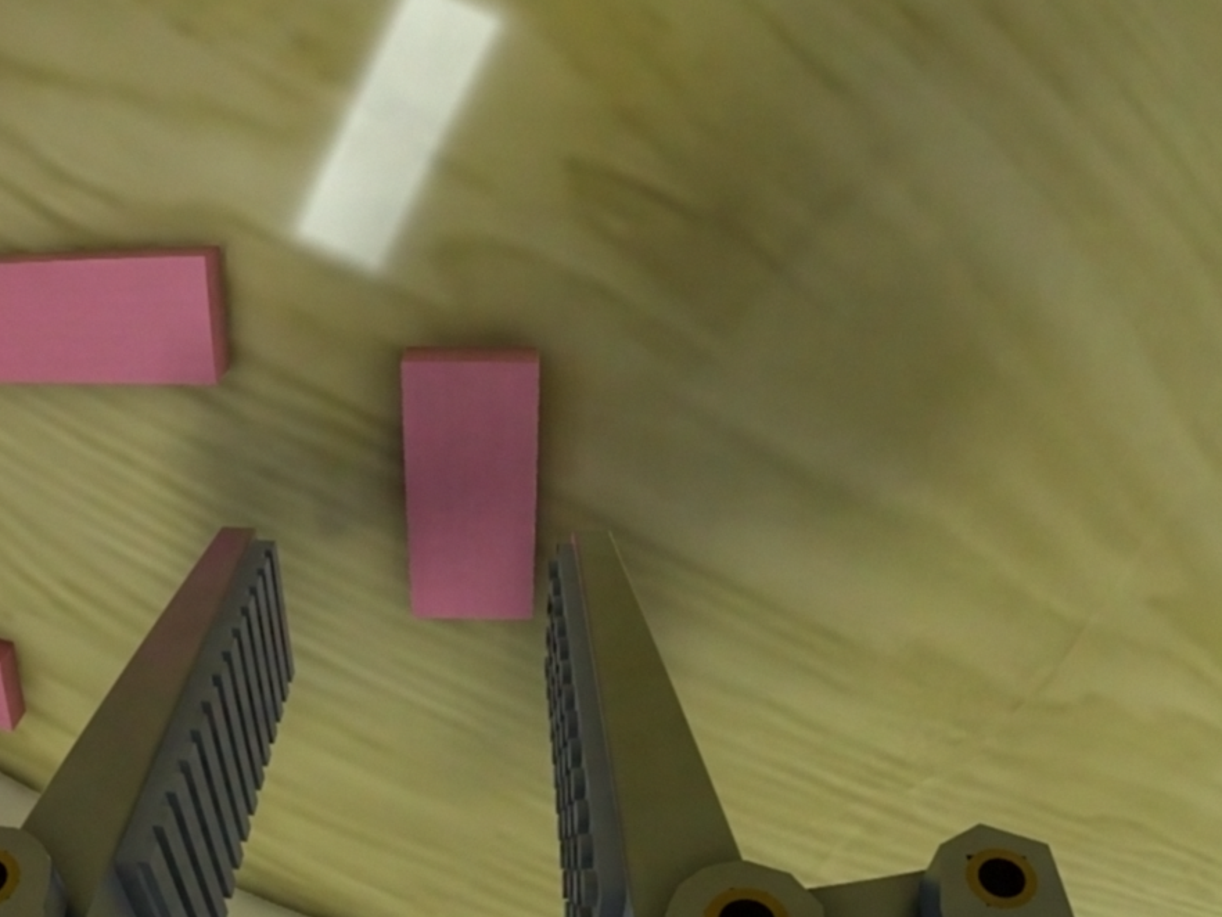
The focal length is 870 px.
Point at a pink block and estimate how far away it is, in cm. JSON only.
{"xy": [474, 455], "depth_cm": 13.1}
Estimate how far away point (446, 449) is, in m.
0.131
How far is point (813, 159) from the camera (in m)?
0.121
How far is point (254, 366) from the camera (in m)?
0.135
